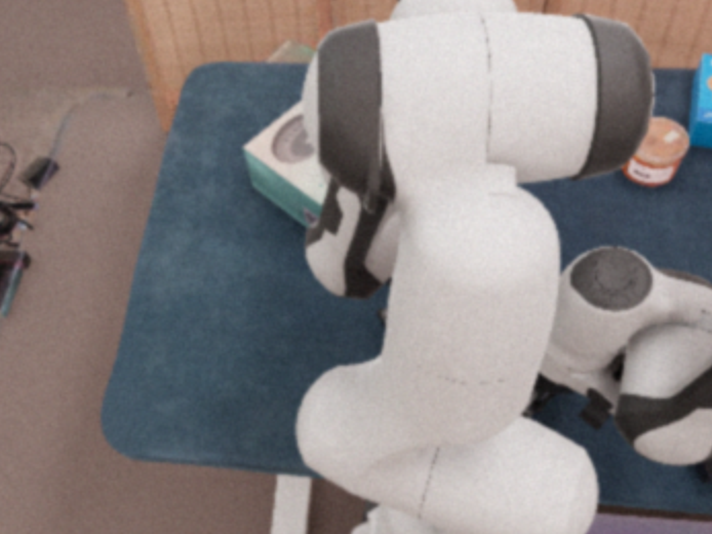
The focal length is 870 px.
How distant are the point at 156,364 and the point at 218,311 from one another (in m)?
0.115

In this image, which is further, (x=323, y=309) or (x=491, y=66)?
(x=323, y=309)

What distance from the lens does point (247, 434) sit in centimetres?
113.3

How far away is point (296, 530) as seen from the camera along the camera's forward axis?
1751 mm

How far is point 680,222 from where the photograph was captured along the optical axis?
127.6cm

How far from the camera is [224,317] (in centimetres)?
122.5

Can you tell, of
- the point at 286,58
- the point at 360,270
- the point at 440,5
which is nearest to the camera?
the point at 440,5

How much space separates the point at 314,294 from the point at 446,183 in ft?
2.340

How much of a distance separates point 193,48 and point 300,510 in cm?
111.4

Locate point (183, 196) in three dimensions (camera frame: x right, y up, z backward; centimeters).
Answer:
(-26.8, 11.0, -134.0)

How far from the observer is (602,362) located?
925mm

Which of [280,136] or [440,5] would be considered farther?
[280,136]

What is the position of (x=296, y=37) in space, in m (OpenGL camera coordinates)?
(-0.144, 0.545, -2.076)

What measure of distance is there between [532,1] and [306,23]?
507 millimetres

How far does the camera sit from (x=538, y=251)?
1.721 feet

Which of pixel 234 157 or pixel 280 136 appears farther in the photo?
pixel 234 157

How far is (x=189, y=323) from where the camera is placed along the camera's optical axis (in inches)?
48.10

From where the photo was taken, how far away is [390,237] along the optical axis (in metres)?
0.909

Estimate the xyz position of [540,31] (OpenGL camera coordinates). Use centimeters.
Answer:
(10.9, 14.0, -53.4)

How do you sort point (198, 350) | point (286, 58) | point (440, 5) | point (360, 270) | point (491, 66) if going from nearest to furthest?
point (491, 66) → point (440, 5) → point (360, 270) → point (198, 350) → point (286, 58)

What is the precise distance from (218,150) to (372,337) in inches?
16.33

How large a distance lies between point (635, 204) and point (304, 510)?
906 millimetres

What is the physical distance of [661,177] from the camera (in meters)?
1.292
